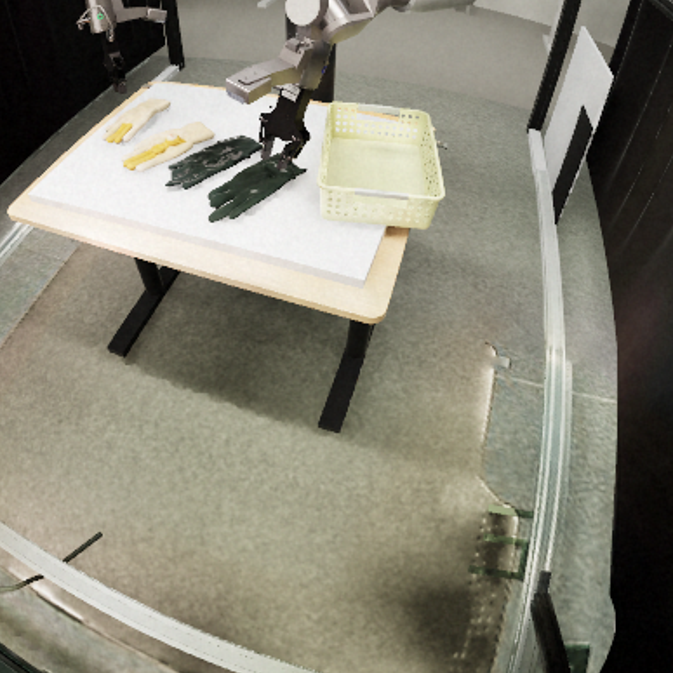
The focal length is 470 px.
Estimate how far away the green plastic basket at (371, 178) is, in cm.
80.5
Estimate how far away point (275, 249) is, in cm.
74.5
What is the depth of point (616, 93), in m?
1.374
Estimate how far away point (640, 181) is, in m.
1.134
